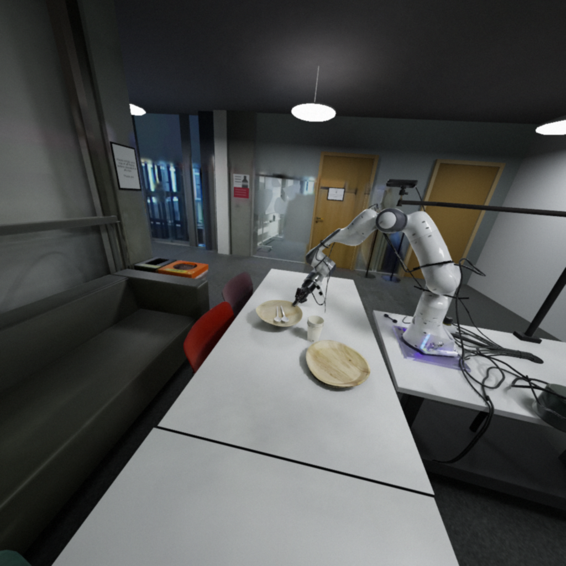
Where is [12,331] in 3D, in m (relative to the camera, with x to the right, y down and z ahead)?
(-1.358, 0.246, 1.070)

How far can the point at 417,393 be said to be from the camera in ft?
2.59

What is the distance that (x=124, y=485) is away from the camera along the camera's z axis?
0.49 metres

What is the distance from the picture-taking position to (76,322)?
1.34 meters

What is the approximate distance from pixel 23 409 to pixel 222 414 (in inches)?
41.12

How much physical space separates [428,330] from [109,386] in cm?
159.0

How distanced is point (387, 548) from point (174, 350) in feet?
4.78

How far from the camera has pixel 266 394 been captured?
0.74 m

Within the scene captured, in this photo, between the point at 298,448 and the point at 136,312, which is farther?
the point at 136,312

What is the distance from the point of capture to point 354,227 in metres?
1.02

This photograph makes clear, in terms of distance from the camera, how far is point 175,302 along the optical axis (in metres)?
1.72

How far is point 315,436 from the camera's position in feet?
2.04

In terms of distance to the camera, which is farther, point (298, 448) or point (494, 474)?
point (494, 474)

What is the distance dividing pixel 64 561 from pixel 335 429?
2.011 ft

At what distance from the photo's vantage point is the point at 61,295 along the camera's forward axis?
1.37 metres

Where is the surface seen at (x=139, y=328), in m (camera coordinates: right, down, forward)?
(-1.059, 0.331, 1.565)

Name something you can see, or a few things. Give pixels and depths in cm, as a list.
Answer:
- beige wood-grained plate (324, 361): 89.1 cm

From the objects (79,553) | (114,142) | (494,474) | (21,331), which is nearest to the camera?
(79,553)
